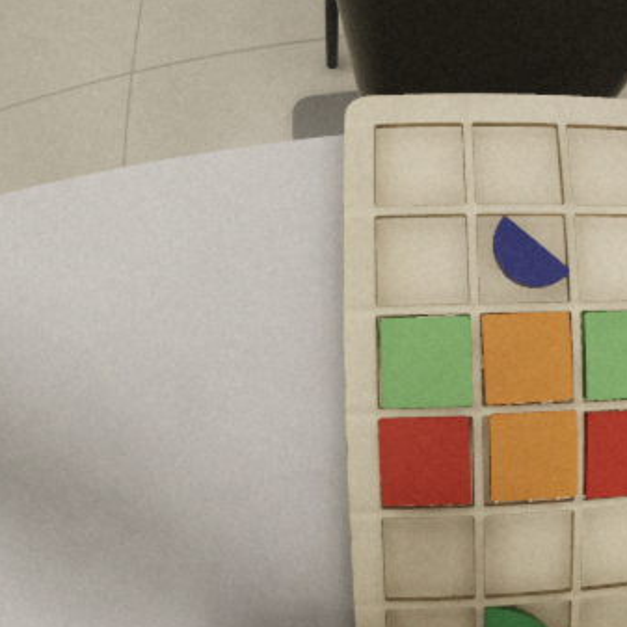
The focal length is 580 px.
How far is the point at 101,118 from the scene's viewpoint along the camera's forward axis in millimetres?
1049

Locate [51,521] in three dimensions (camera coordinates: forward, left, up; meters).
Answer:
(0.187, 0.098, -0.073)

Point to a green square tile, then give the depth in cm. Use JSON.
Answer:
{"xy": [440, 352], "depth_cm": 15.8}

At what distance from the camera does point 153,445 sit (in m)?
0.181

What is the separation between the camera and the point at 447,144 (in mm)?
167

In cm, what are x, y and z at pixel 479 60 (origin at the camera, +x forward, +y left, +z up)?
(25.1, -7.6, 12.3)

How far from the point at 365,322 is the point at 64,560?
14.0cm

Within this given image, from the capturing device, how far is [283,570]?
16.9cm

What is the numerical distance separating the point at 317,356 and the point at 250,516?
0.055 meters

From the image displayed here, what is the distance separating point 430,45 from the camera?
23.9 centimetres

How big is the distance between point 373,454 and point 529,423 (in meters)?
0.045

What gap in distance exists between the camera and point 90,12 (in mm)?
1090

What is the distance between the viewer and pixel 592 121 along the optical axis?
0.512 ft

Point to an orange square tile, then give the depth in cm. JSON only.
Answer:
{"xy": [527, 348], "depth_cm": 15.3}

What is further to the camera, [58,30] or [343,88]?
[58,30]

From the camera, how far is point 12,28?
1136 mm

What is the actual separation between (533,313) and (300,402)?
0.241ft

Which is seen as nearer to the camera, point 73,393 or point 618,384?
point 618,384
